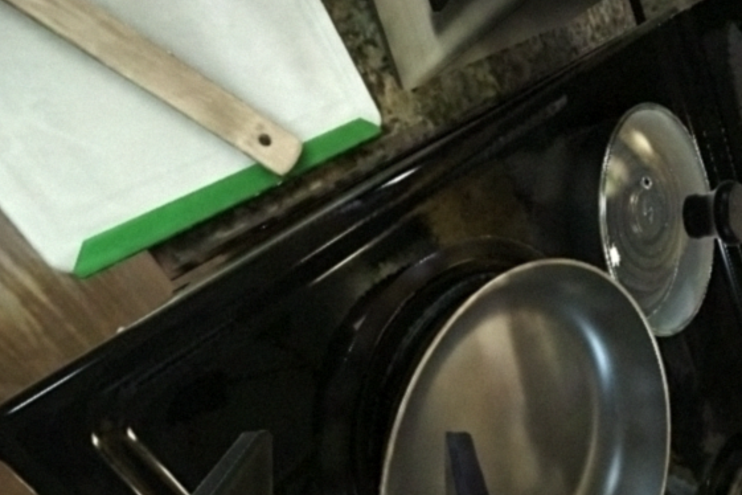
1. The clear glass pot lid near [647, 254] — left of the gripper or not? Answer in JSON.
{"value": false}
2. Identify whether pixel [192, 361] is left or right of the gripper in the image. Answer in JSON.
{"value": "left"}
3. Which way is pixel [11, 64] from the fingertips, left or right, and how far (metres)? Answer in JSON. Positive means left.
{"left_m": 0.171}
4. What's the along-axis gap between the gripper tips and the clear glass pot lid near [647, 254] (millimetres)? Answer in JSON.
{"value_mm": 183}
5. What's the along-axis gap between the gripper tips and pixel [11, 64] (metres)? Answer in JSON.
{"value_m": 0.077}
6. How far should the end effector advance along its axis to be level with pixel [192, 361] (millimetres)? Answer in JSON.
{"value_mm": 65}
